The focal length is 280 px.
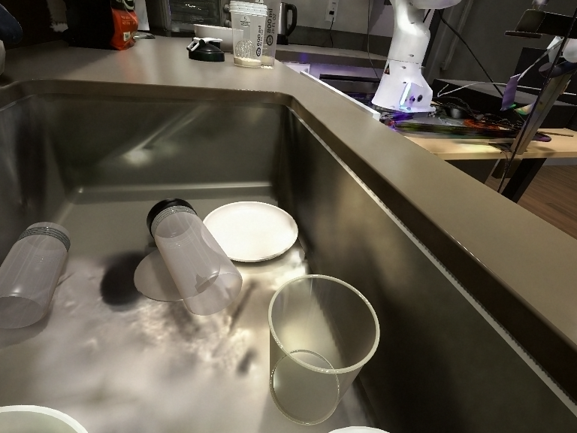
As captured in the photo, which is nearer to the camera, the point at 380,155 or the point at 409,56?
the point at 380,155

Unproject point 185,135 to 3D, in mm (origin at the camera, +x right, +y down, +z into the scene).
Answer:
(-189, -149, 513)

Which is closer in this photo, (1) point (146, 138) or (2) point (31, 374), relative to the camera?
(2) point (31, 374)

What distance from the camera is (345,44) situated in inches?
76.54

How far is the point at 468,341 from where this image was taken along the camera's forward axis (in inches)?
6.49

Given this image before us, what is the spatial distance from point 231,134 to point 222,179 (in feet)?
0.316

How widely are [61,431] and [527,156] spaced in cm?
113.0

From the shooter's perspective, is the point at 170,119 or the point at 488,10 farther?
the point at 488,10

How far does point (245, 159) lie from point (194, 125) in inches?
4.48

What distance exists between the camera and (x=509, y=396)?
0.144 metres

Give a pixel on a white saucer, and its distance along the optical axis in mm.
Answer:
(237, 222), 482 mm

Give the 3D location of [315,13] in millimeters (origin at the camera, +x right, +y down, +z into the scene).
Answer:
(178, -1320, 1810)

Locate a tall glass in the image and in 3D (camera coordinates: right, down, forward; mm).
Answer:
[336, 332], at (47, 114, 274)

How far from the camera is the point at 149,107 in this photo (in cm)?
47.2

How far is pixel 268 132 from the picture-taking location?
0.549 meters

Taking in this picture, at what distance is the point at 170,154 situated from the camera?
0.526 m

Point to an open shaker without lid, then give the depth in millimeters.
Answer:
(246, 49), 695 millimeters

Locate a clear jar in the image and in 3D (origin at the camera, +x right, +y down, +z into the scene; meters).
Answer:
[197, 264], at (-0.100, 0.053, 0.308)

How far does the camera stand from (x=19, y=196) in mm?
363

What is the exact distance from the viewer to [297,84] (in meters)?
0.588

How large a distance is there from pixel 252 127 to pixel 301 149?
0.486ft
